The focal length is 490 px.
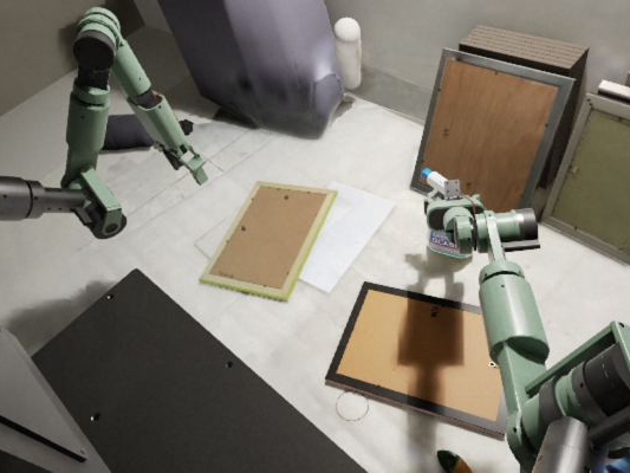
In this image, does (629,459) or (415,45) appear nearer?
(629,459)

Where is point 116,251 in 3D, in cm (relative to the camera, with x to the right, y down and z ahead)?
(-56.2, 4.2, 138.8)

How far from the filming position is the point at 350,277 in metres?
1.158

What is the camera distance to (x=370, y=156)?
1410 millimetres

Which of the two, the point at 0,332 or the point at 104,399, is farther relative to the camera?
the point at 104,399

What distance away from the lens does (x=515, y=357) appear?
513 millimetres

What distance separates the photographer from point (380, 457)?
0.892 meters

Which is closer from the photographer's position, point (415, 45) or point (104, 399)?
point (104, 399)

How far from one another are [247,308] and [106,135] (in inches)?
35.15

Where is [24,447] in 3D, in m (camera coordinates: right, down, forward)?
(-0.188, 0.136, 0.317)

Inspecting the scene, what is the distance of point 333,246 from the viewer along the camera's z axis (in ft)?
4.020

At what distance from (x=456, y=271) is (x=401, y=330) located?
19.9cm

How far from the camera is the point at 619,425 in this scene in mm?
355

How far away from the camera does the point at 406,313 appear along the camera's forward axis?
1.050 metres

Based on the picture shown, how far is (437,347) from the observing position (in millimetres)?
988

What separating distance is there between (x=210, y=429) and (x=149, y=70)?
1.800m

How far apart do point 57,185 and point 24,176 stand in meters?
0.178
